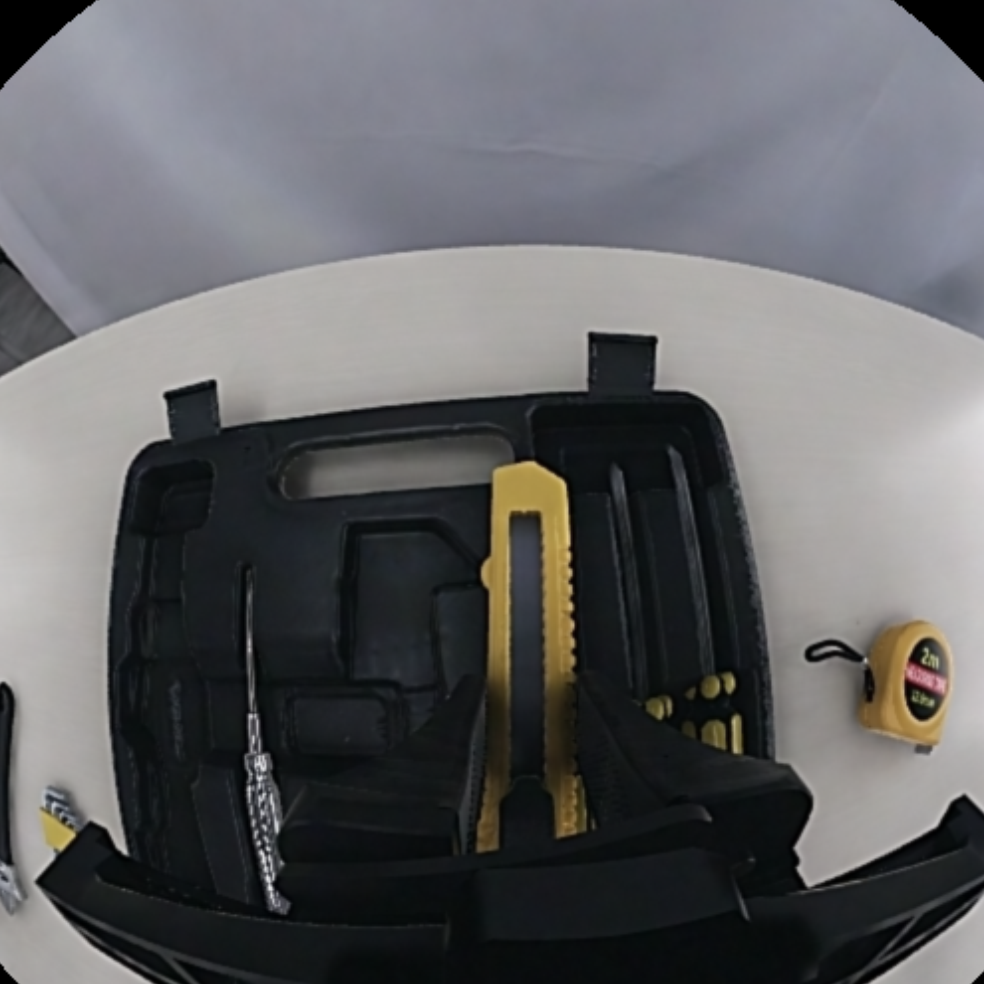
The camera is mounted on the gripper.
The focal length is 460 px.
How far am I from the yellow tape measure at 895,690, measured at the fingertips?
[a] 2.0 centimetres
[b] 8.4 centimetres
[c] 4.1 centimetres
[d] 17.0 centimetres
d
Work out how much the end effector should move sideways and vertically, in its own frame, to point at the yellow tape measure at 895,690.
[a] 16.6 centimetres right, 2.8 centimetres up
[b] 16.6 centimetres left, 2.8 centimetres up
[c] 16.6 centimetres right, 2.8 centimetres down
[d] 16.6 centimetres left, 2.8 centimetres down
c
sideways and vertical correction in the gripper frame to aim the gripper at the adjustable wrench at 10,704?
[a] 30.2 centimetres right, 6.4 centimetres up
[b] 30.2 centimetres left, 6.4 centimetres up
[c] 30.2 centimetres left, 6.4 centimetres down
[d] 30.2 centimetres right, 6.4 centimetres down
c
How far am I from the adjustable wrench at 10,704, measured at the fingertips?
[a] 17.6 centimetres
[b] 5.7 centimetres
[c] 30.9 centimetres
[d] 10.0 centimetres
c
